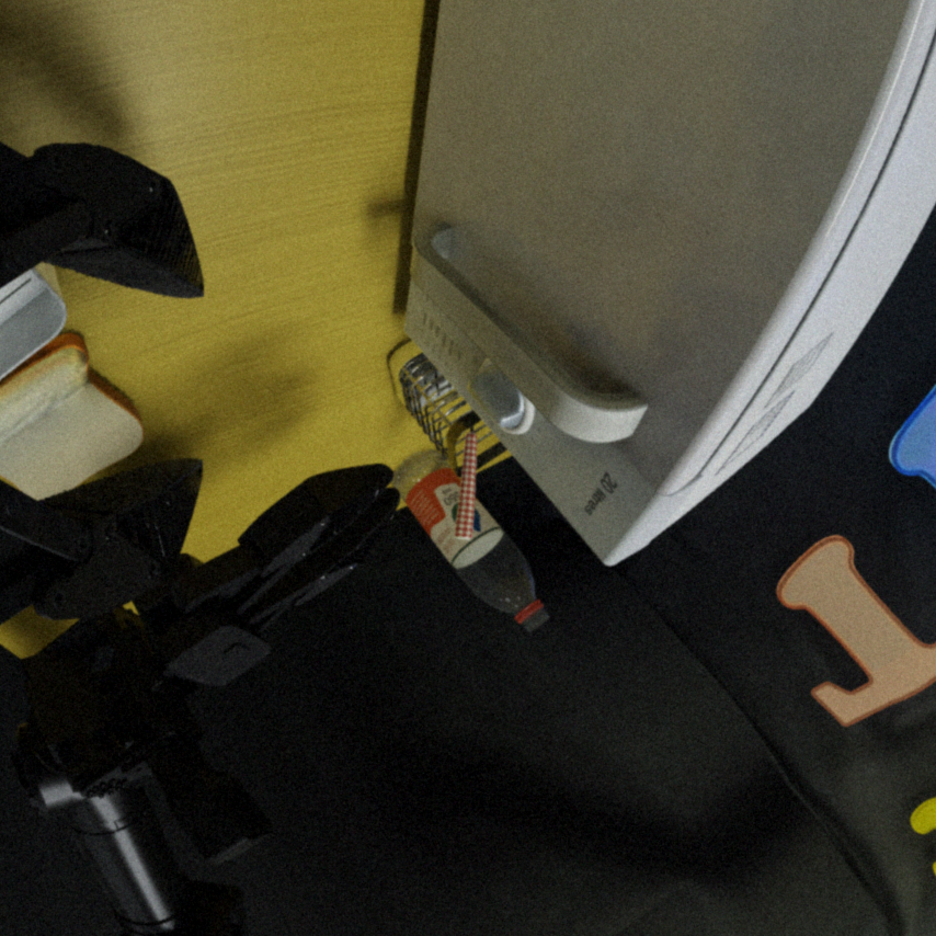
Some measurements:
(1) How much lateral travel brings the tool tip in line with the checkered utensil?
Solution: right by 0.100 m
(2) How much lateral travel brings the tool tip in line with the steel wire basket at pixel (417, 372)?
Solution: right by 0.054 m
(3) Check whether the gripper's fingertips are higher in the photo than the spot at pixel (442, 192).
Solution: no
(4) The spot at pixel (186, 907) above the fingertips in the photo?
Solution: no
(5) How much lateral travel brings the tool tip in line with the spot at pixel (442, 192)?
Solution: right by 0.084 m
